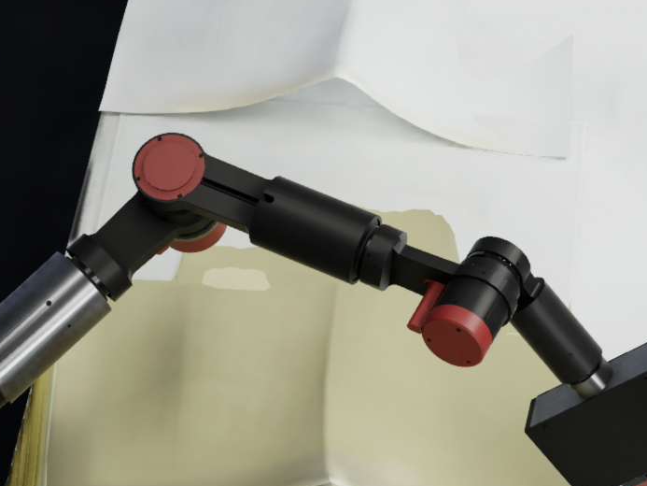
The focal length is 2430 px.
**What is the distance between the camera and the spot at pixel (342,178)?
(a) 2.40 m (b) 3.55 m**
(a) 2.40 m

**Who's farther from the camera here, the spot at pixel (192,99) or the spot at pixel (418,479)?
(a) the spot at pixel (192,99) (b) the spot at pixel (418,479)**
(a) the spot at pixel (192,99)

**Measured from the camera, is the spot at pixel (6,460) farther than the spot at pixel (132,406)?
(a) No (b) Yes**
(b) Yes

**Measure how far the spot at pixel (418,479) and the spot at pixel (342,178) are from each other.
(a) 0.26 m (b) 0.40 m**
(b) 0.40 m

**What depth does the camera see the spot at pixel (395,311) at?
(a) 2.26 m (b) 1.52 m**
(a) 2.26 m

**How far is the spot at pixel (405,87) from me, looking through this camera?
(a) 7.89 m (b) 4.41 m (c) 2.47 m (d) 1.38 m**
(c) 2.47 m

